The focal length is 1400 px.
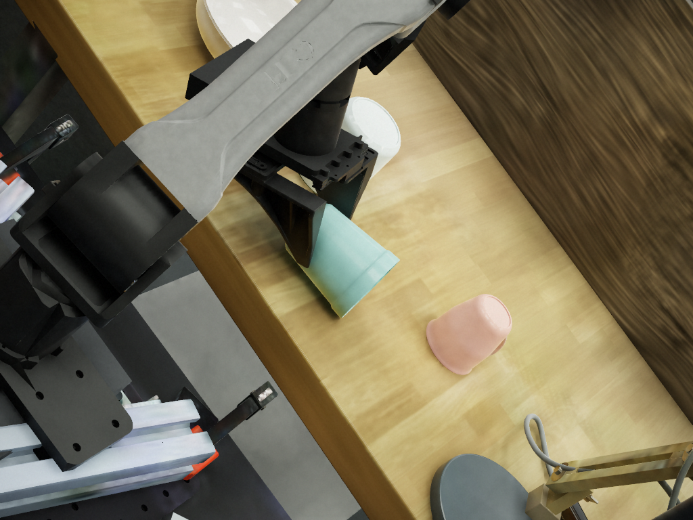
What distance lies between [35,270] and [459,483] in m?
0.51

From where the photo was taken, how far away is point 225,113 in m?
0.83

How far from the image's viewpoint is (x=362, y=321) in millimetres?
1289

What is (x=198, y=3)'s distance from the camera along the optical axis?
1343 millimetres

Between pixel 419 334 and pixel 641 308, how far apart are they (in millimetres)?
386

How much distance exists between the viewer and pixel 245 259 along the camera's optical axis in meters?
1.22

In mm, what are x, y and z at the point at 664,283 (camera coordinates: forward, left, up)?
(1595, -362, -27)

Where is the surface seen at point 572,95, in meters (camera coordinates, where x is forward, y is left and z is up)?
(1.597, -0.257, 0.188)

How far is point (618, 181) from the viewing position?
5.228ft

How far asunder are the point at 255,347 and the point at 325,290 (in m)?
0.08

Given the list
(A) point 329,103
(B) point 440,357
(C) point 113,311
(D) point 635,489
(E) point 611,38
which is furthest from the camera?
(E) point 611,38

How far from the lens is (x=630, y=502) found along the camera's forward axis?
4.695 feet

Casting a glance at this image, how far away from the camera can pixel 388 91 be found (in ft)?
5.16

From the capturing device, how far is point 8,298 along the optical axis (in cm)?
85.8

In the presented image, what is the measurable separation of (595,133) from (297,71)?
0.82 meters

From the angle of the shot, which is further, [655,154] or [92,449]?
[655,154]

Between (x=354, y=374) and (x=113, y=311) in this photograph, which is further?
(x=354, y=374)

